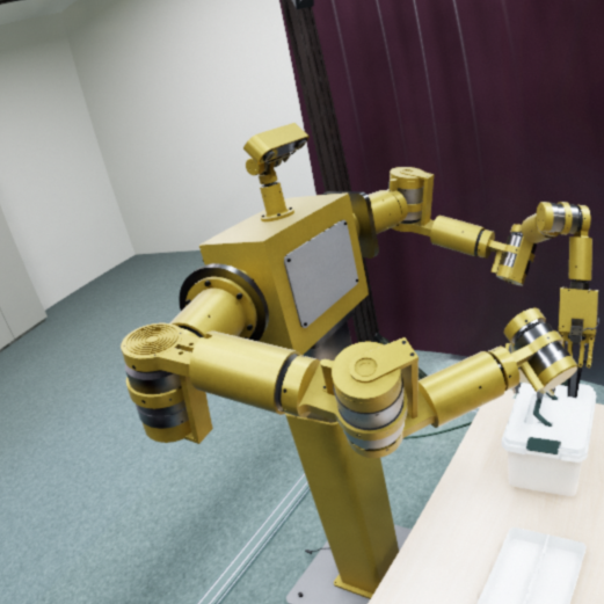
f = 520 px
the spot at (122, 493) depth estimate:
2.28 metres
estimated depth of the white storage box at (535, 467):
0.94 metres
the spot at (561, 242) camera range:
2.08 metres
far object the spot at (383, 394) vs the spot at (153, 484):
The spot at (153, 484)
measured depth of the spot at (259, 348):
0.64 metres
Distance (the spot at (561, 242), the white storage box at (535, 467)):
1.44 metres
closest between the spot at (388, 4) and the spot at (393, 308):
The spot at (388, 4)
